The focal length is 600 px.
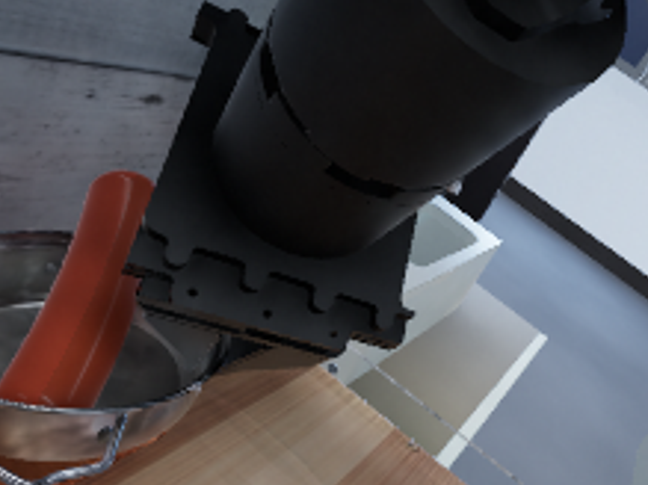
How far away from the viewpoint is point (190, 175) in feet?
0.60

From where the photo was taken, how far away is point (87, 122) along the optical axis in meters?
0.29

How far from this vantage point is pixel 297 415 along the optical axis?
0.33 meters

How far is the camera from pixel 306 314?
18.6 cm

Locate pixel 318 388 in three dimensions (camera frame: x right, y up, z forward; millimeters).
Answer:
(5, -84, 350)

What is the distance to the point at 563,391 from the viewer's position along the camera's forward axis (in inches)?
60.46

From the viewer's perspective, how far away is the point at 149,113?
31.5 cm

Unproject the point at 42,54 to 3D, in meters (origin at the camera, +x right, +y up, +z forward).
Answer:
(-0.090, 0.065, 0.262)

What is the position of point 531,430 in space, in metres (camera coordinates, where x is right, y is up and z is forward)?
(0.503, -0.447, 1.319)

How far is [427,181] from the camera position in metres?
0.13

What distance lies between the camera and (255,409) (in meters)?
0.32

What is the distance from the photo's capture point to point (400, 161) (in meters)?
0.12

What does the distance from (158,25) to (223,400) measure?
17.0cm

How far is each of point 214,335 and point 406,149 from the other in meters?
0.10
